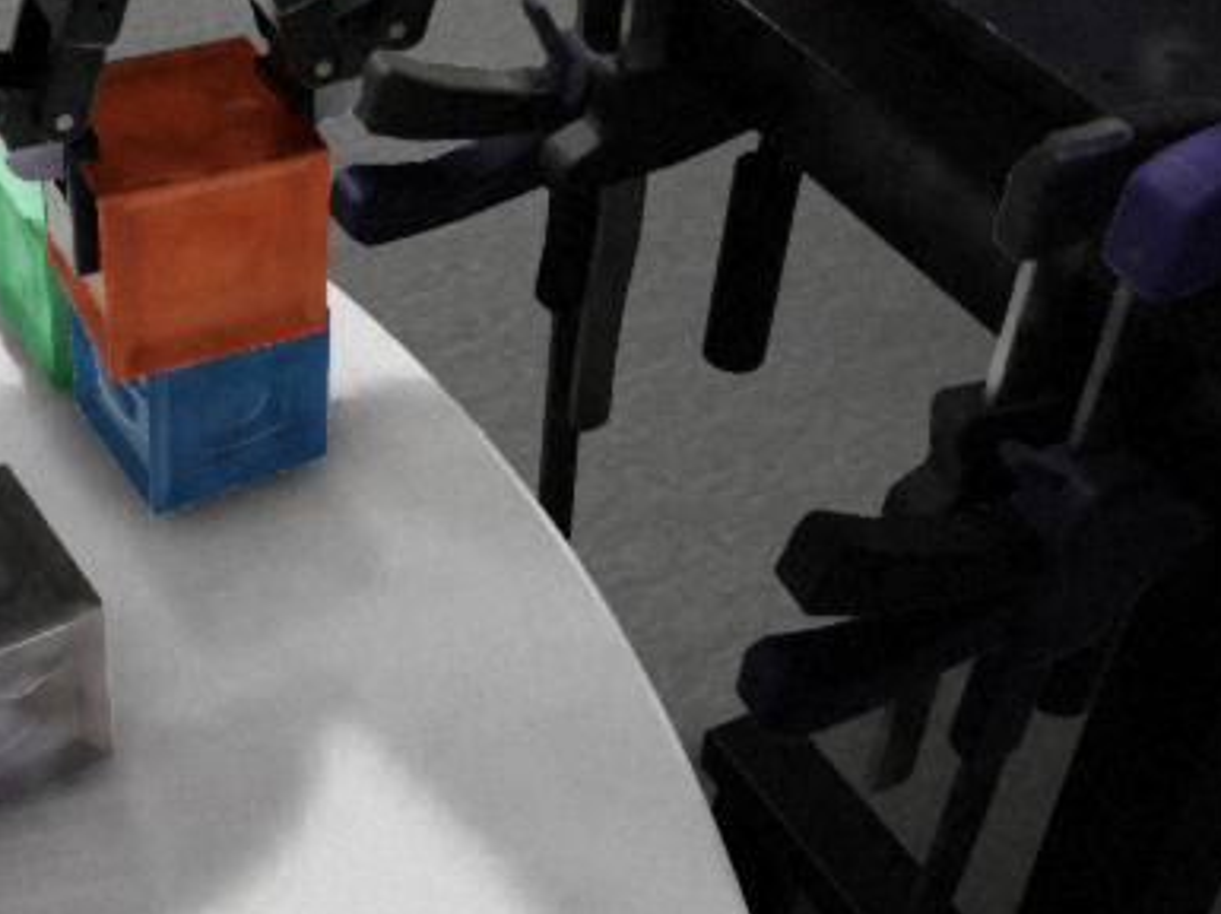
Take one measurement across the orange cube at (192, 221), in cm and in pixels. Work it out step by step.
Real size ~ 7.3 cm
Opposite edges: (158, 51), (219, 354)
Apparent size = sqrt((219 - 158)**2 + (354 - 51)**2) = 309 px
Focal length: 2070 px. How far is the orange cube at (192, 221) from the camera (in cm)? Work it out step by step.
Distance from the camera = focal length * real size / apparent size = 2070 * 7.3 / 309 = 48.9 cm
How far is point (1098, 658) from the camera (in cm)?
63.5
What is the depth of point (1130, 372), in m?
0.506
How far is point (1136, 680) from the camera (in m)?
0.924
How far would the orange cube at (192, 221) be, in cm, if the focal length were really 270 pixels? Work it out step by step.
Distance from the camera = focal length * real size / apparent size = 270 * 7.3 / 309 = 6.4 cm
